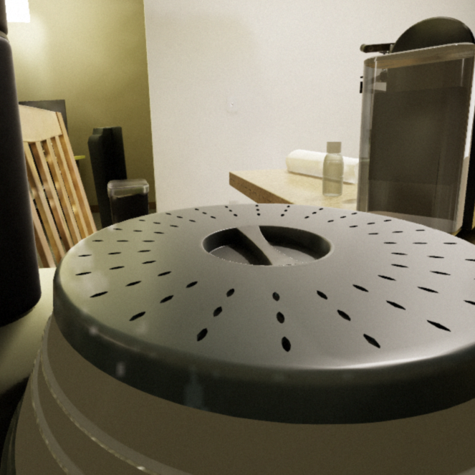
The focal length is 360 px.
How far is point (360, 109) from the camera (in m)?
2.490
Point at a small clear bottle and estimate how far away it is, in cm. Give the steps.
Position in the image: (334, 179)
Opposite edges: (333, 153), (333, 196)
Apparent span = 196 - 153 = 43 px
Physical span ≈ 7.5 cm
Distance = focal length * physical span / apparent span = 360 * 7.5 / 43 = 62.8 cm
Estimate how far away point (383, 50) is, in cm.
135.4
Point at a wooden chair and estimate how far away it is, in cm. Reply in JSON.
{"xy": [34, 124], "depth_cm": 74.1}
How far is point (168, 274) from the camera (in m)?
0.150
